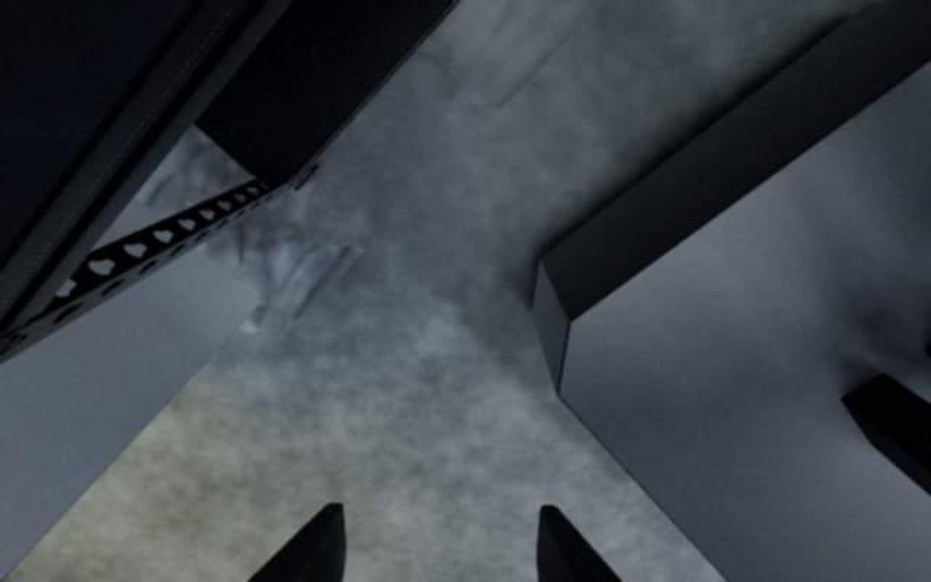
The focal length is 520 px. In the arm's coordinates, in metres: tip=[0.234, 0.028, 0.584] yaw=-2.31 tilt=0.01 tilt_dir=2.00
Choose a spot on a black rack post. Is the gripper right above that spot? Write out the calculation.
Black rack post: at (156, 256)
Where the gripper would land: (458, 153)
Offset right in the picture ≈ -0.198 m
Offset up in the picture ≈ -0.026 m
Picture right, in the arm's axes = (cos(yaw), sin(yaw)) = (cos(-2.31), sin(-2.31)) = (-0.674, -0.739)
Picture up, in the arm's axes = (-sin(yaw), cos(yaw)) = (0.739, -0.674)
Move = offset right * picture right + offset up * picture up = -0.198 * (-0.674, -0.739) + (-0.026) * (0.739, -0.674) = (0.114, 0.164) m
Target = tip + move = (0.234, 0.028) + (0.114, 0.164) = (0.348, 0.192) m
Length of the move = sqrt(0.114^2 + 0.164^2) = 0.200 m
Lined up (within 0.02 m)? 0.200 >= 0.02, so no
